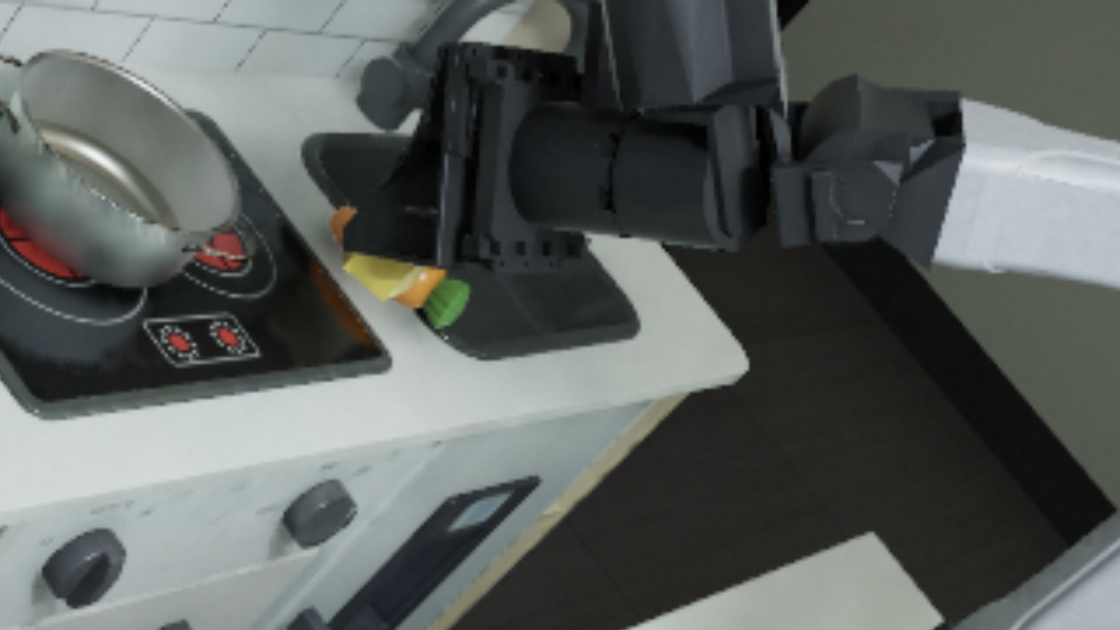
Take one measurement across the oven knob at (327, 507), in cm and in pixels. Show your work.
True size: about 4.0 cm
Edge pixels: (290, 535), (349, 491)
Size in the image = sqrt((349 - 290)^2 + (535 - 491)^2) = 74 px
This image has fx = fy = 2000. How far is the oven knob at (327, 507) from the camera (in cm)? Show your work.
Distance = focal length * true size / size in the image = 2000 * 4.0 / 74 = 108.1 cm
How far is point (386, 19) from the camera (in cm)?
126.1
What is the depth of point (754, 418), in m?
2.81
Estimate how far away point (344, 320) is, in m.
1.09
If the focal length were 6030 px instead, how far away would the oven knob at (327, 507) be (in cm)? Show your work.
Distance = focal length * true size / size in the image = 6030 * 4.0 / 74 = 325.9 cm
